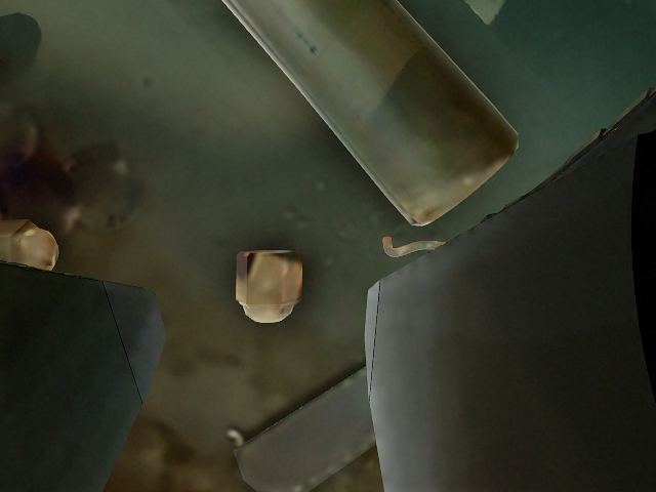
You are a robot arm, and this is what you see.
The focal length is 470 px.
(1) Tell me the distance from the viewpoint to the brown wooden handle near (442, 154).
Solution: 10.9 centimetres
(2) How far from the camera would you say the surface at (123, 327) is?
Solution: 6.9 centimetres
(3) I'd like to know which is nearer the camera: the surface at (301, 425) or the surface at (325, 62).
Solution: the surface at (325, 62)
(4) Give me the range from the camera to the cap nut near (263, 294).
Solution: 13.0 centimetres
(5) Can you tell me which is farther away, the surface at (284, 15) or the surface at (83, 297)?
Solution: the surface at (284, 15)
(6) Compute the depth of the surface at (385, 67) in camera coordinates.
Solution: 10.8 centimetres
